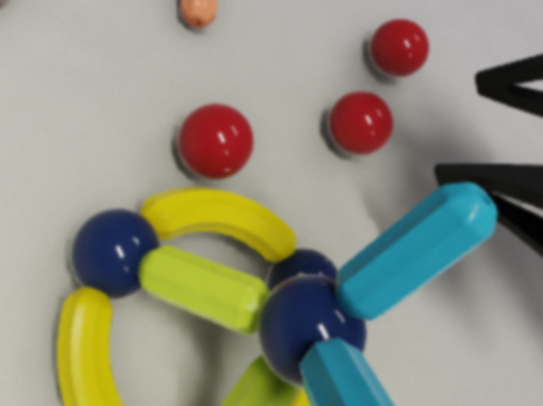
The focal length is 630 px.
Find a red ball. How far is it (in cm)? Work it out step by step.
Position in the image: (356, 134)
Endpoints: (327, 123), (393, 123)
Apparent size = 393 - 327 = 66 px
True size ≈ 3.4 cm
Distance = focal length * true size / apparent size = 630 * 3.4 / 66 = 32.5 cm
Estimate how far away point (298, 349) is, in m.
0.19
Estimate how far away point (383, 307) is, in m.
0.18
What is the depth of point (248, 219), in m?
0.28
